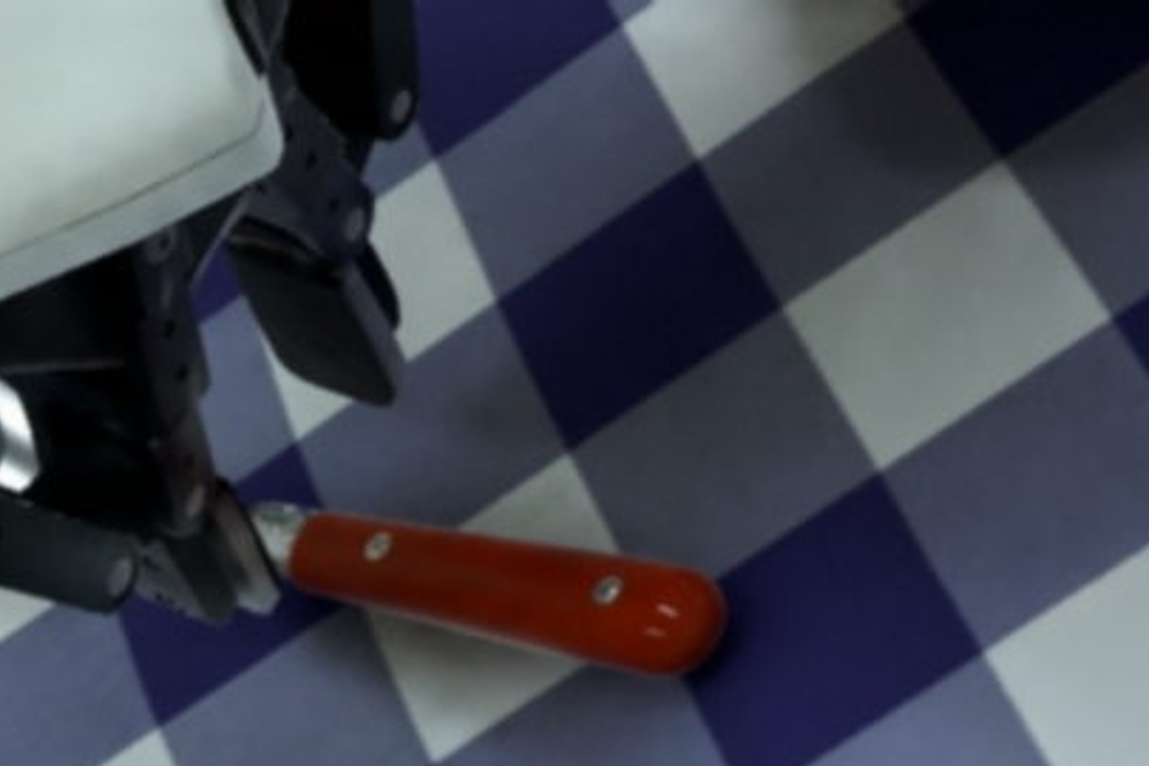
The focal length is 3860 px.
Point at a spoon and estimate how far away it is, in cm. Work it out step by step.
Position in the image: (367, 554)
Edges: (473, 635), (491, 536)
Size in pixels = sqrt((491 - 473)^2 + (635 - 536)^2) = 101 px
Real size ≈ 1.6 cm
Distance = focal length * real size / size in pixels = 3860 * 1.6 / 101 = 61.1 cm
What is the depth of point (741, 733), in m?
0.561
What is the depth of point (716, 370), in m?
0.609
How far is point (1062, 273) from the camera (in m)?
0.578
